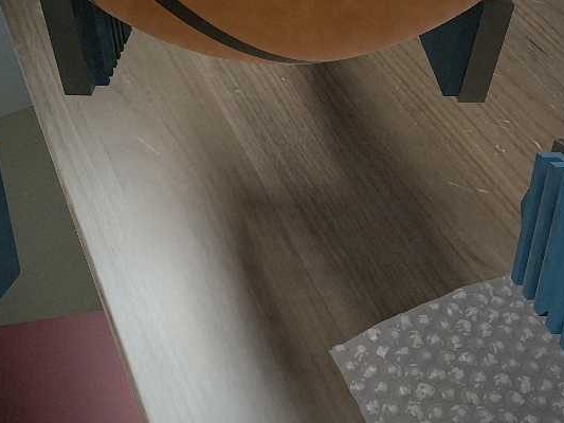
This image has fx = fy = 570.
The point at (521, 36) farther than the point at (441, 155) by? Answer: 5.6 centimeters more distance.
Which is closer to the camera if you compare the point at (437, 198) and the point at (229, 333)? Answer: The point at (229, 333) is closer to the camera.
distance camera the point at (2, 410) Answer: About 79.0 centimeters.
